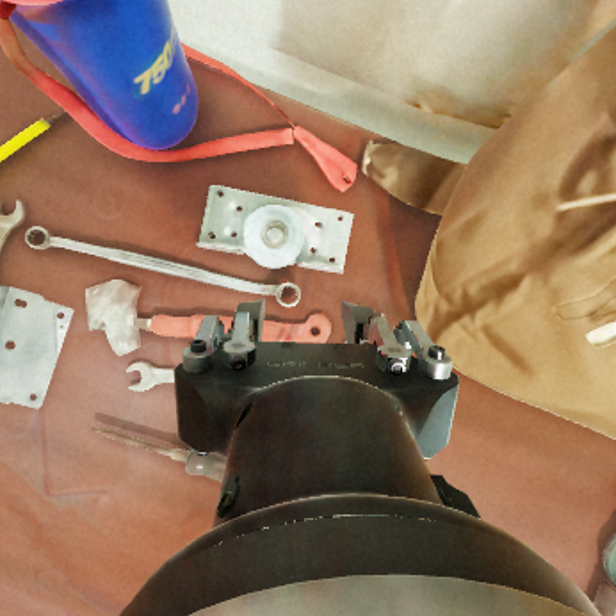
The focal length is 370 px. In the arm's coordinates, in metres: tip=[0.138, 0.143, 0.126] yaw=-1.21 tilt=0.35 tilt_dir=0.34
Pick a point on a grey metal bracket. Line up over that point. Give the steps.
Grey metal bracket: pixel (8, 324)
Going straight down, the gripper lands at: (298, 307)
Gap right in the picture ≈ -0.221 m
Gap up in the picture ≈ -0.020 m
Picture right, in the arm's axes = (cos(yaw), sin(yaw)) = (cos(-1.21), sin(-1.21)) = (0.353, -0.936)
Picture up, in the arm's axes = (-sin(yaw), cos(yaw)) = (0.936, 0.353)
Move = gap right * picture right + gap up * picture up = -0.221 * (0.353, -0.936) + (-0.020) * (0.936, 0.353) = (-0.097, 0.200) m
Goal = tip + move = (0.138, 0.143) + (-0.097, 0.200) = (0.041, 0.343) m
Distance to move = sqrt((-0.097)^2 + 0.200^2) = 0.222 m
Lined up to begin with (within 0.02 m)? 0.222 >= 0.02, so no
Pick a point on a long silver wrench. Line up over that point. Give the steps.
Long silver wrench: pixel (146, 262)
Going straight down, the gripper lands at: (298, 307)
Gap right in the picture ≈ -0.115 m
Gap up in the picture ≈ 0.029 m
Picture right, in the arm's axes = (cos(yaw), sin(yaw)) = (cos(-1.21), sin(-1.21)) = (0.353, -0.936)
Picture up, in the arm's axes = (-sin(yaw), cos(yaw)) = (0.936, 0.353)
Move = gap right * picture right + gap up * picture up = -0.115 * (0.353, -0.936) + 0.029 * (0.936, 0.353) = (-0.013, 0.118) m
Goal = tip + move = (0.138, 0.143) + (-0.013, 0.118) = (0.125, 0.261) m
Distance to move = sqrt((-0.013)^2 + 0.118^2) = 0.119 m
Lined up to begin with (within 0.02 m)? 0.119 >= 0.02, so no
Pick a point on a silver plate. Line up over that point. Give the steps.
Silver plate: pixel (282, 237)
Going straight down, the gripper lands at: (298, 307)
Gap right in the picture ≈ -0.014 m
Gap up in the picture ≈ 0.050 m
Picture right, in the arm's axes = (cos(yaw), sin(yaw)) = (cos(-1.21), sin(-1.21)) = (0.353, -0.936)
Picture up, in the arm's axes = (-sin(yaw), cos(yaw)) = (0.936, 0.353)
Move = gap right * picture right + gap up * picture up = -0.014 * (0.353, -0.936) + 0.050 * (0.936, 0.353) = (0.042, 0.031) m
Goal = tip + move = (0.138, 0.143) + (0.042, 0.031) = (0.180, 0.174) m
Distance to move = sqrt(0.042^2 + 0.031^2) = 0.052 m
Lined up to begin with (within 0.02 m)? 0.052 >= 0.02, so no
